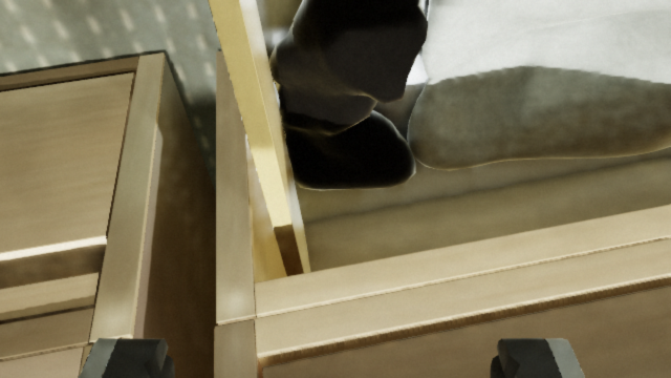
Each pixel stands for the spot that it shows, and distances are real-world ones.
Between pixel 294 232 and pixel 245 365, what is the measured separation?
0.294 feet

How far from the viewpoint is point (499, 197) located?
510 millimetres

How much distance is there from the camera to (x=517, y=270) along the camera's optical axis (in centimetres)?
25.2

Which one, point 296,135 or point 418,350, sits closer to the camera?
point 418,350

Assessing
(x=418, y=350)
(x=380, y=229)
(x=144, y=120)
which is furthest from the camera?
(x=380, y=229)

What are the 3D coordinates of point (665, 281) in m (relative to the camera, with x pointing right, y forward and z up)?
(0.164, 0.248, -0.046)

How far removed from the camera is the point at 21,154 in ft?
1.087

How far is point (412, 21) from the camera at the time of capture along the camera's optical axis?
305 mm

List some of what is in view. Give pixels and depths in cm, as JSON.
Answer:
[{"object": "black cloth", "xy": [325, 50], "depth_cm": 31.1}]

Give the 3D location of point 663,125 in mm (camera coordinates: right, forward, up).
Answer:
(255, 388, 49)

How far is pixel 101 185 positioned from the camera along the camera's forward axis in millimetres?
309

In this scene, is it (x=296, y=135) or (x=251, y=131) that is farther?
(x=296, y=135)

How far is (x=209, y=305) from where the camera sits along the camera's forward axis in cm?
41.4

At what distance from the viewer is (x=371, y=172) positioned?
1.414ft

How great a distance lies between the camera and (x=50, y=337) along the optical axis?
0.791ft

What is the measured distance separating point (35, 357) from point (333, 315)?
142 millimetres

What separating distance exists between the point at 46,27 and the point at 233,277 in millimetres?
267

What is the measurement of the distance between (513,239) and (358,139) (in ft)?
0.556
